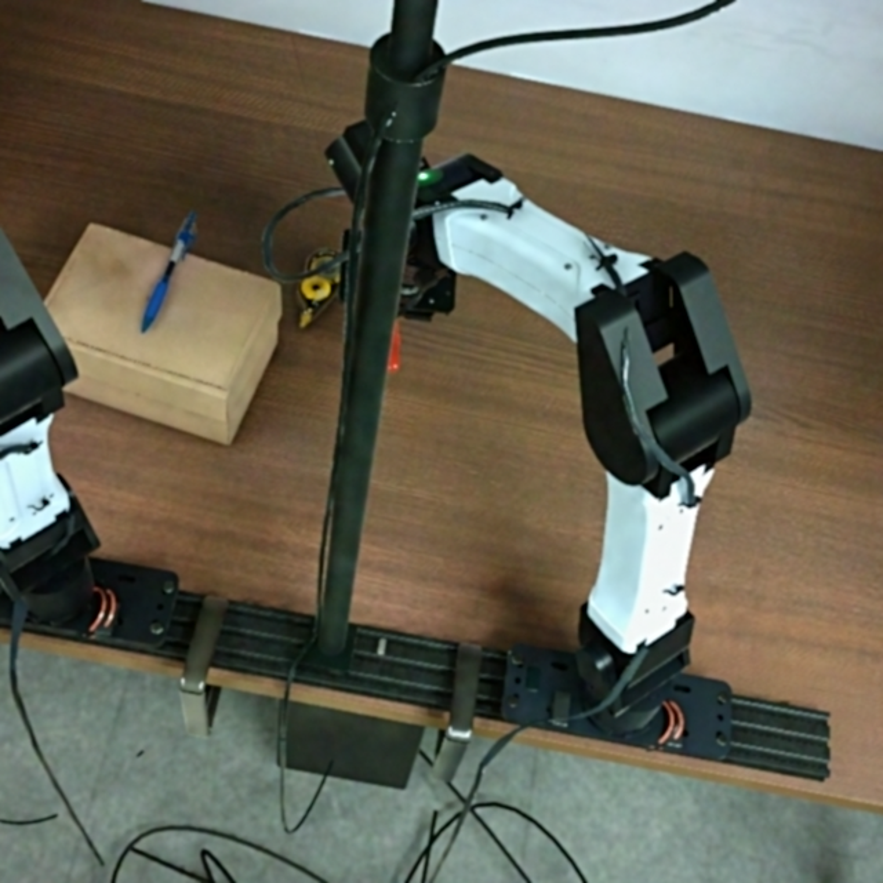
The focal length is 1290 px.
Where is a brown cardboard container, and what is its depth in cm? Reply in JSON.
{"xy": [224, 313], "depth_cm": 120.8}
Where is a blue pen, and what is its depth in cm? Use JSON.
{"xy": [153, 309], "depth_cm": 118.8}
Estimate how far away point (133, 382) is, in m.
1.189
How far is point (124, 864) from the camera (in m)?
1.750
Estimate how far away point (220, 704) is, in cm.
187.7
